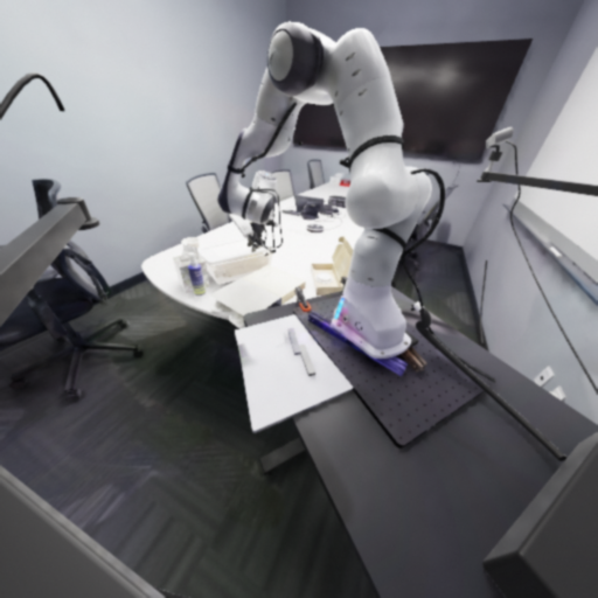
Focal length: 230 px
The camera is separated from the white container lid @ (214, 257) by 108.5 cm.
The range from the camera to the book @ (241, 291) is 101.1 cm.
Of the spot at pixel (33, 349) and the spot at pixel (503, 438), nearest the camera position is the spot at pixel (503, 438).
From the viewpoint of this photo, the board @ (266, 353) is 59.8 cm away.
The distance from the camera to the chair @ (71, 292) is 131.8 cm.
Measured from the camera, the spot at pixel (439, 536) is 34.8 cm away.
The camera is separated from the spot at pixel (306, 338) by 65.4 cm.
